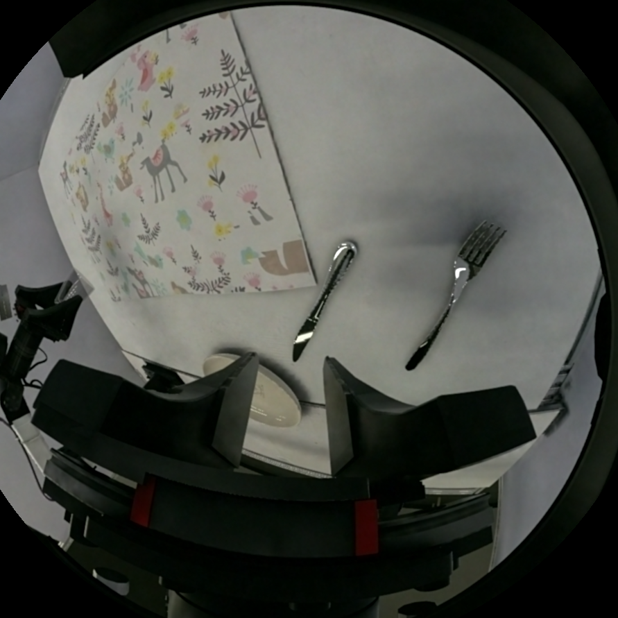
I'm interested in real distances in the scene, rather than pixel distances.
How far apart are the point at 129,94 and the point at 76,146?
8.60 inches

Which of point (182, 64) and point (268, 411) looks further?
point (268, 411)

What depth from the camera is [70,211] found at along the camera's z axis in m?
0.35

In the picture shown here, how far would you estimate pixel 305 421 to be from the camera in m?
0.44

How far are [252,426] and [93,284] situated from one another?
587mm

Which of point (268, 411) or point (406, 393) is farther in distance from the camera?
point (268, 411)

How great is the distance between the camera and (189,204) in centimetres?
23.8

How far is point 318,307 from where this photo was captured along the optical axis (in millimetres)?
256

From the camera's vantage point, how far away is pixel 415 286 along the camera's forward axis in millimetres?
210

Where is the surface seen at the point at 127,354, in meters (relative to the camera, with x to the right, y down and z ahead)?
(-0.644, 0.171, 0.707)

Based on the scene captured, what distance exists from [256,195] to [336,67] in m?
0.13

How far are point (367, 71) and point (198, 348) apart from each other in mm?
468

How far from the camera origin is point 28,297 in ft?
0.75

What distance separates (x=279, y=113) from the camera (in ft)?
0.51

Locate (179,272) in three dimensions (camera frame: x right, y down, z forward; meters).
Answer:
(-0.183, -0.049, 0.313)

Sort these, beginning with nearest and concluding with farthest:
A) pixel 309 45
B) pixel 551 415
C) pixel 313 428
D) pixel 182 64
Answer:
1. pixel 309 45
2. pixel 182 64
3. pixel 551 415
4. pixel 313 428

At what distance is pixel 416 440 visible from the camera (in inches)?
1.52
